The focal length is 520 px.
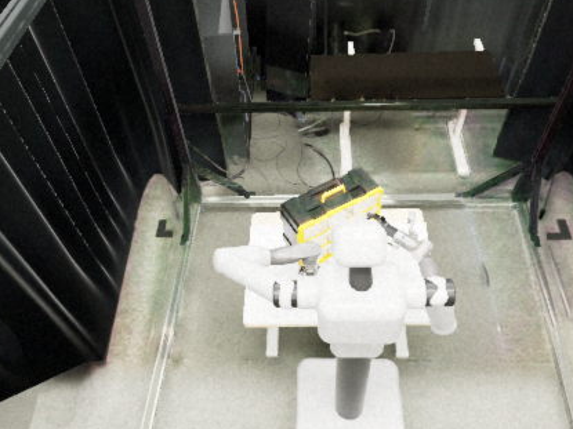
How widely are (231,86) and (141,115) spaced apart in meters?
0.615

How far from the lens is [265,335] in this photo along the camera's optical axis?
2.882 m

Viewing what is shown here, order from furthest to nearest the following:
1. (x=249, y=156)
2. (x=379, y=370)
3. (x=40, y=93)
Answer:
(x=249, y=156)
(x=379, y=370)
(x=40, y=93)

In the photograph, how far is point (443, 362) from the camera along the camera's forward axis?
2.744 m

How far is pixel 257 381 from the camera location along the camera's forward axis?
2.723 metres

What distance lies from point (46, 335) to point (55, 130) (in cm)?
102.8

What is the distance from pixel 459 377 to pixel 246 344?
1.124 meters

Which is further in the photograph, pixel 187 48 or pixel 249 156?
pixel 249 156

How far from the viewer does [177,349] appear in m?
2.854

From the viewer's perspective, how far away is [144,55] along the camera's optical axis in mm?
2813

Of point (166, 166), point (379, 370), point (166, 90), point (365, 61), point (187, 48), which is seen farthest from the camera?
point (166, 166)

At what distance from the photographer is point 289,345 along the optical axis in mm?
2840

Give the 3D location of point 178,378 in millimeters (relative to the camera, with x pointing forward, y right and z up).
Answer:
(2751, -571, -871)

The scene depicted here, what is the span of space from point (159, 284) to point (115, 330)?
1.185 ft

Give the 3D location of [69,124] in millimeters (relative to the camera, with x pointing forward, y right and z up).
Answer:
(2585, -1087, 450)

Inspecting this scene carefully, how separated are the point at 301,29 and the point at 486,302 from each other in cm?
200.5

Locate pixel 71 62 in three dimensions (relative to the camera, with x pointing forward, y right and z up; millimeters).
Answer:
(2588, -1082, 763)

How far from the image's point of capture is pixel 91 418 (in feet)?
8.659

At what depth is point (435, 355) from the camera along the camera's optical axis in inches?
109.05

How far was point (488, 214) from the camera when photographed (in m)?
3.336

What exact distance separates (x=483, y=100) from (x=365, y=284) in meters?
1.693

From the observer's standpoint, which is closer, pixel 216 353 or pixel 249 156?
pixel 216 353

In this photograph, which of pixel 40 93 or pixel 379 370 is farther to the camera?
pixel 379 370
